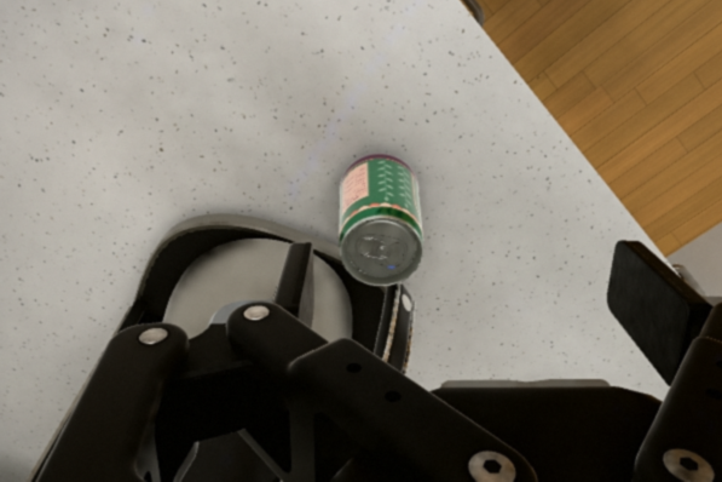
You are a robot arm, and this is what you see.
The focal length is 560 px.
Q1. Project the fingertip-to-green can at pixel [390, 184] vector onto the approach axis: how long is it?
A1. around 19.1 cm

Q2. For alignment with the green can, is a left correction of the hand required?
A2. yes

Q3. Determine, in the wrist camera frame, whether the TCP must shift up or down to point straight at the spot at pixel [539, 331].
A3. down

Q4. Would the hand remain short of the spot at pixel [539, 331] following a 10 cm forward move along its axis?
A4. yes

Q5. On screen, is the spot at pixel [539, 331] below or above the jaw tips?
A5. below

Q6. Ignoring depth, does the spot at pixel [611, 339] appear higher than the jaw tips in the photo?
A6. no

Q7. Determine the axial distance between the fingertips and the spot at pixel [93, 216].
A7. around 25.3 cm

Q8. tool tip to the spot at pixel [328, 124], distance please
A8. around 24.7 cm

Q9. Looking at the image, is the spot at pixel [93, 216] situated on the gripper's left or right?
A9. left

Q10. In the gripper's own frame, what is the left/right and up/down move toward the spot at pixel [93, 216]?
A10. 23.5 cm left and 8.6 cm down

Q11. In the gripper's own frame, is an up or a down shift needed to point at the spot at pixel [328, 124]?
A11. down

